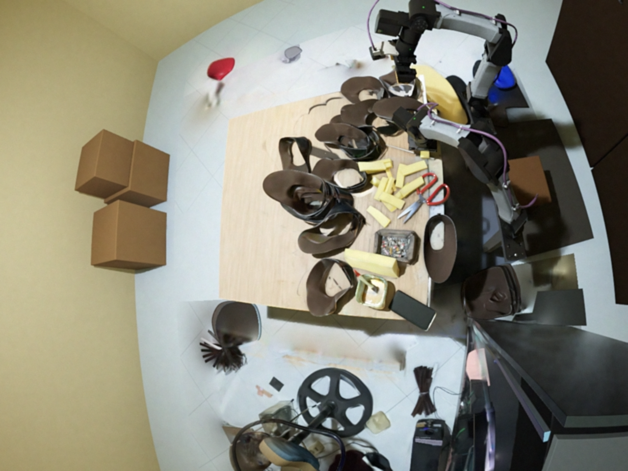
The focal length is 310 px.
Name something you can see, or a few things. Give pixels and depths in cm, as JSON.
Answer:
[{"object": "black box", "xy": [425, 435], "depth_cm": 120.9}, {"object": "grey tray", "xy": [409, 249], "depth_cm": 99.1}]

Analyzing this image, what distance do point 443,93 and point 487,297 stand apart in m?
1.111

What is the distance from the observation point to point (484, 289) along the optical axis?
1.264 metres

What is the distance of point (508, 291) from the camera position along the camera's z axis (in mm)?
1214

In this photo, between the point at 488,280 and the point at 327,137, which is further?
the point at 488,280

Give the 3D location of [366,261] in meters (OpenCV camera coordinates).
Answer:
(0.174, 0.086, 0.992)

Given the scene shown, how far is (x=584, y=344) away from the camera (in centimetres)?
65.0

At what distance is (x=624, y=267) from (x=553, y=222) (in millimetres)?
488

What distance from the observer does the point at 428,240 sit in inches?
39.22

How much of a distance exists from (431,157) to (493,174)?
42.7cm

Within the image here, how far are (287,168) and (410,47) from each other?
0.717m

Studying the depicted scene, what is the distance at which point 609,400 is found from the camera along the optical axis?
0.236 metres

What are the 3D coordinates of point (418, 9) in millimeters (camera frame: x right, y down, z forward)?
(250, -541, 559)

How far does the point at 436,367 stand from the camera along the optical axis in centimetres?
142.5

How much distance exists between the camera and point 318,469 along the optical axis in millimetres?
915

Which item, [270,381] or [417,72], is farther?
[270,381]

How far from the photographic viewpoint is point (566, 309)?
118.4 cm

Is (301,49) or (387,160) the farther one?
(301,49)
